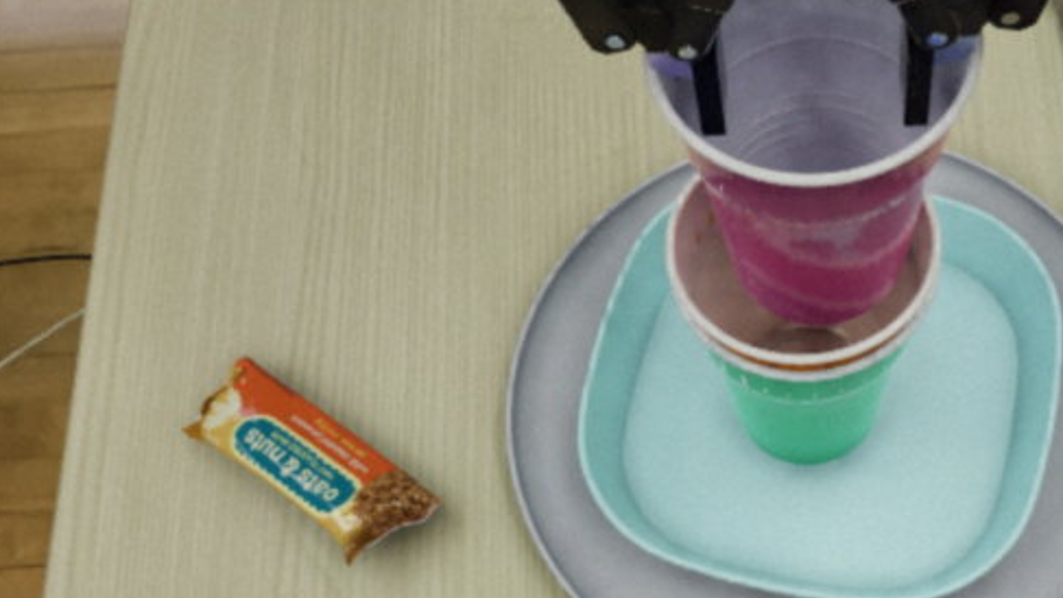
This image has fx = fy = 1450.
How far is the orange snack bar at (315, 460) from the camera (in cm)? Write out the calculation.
True size ≈ 4.1 cm
Edge pixels: (285, 498), (344, 425)
Apparent size = √((344 − 285)² + (498 − 425)²) = 94 px
Depth = focal length × true size ÷ apparent size = 1450 × 4.1 ÷ 94 = 63.2 cm
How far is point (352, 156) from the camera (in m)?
0.683
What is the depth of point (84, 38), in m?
1.661
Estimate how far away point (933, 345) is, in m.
0.610
